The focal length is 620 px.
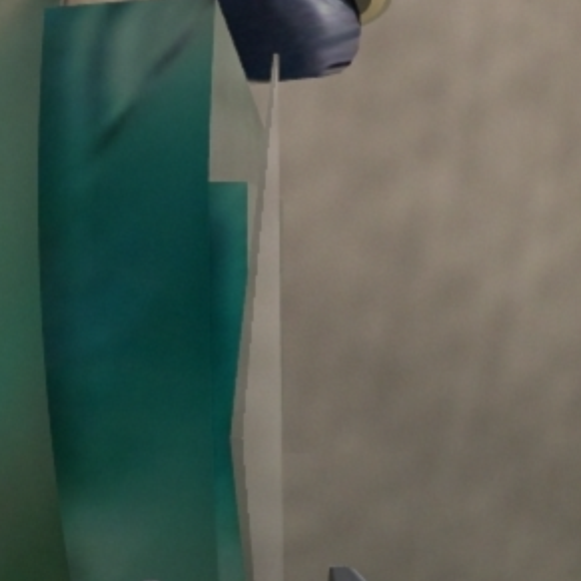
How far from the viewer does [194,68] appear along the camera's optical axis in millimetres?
146

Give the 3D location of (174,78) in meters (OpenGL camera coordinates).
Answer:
(-0.029, 0.053, -0.146)

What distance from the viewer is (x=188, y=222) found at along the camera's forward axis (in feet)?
0.496

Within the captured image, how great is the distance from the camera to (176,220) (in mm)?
151

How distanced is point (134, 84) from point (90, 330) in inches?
2.52

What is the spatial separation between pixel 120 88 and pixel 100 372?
0.074 meters

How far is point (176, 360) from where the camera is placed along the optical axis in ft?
0.512

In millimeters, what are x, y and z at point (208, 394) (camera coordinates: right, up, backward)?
(-21, -27, -157)

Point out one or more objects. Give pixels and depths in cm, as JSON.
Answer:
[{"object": "glass pane", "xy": [258, 246], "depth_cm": 15.0}]

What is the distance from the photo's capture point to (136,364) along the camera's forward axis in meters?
0.156

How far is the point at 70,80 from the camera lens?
146mm

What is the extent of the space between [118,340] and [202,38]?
8.0cm

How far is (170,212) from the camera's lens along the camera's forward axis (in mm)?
151

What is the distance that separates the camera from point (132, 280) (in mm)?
153

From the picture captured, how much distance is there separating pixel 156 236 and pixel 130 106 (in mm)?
34
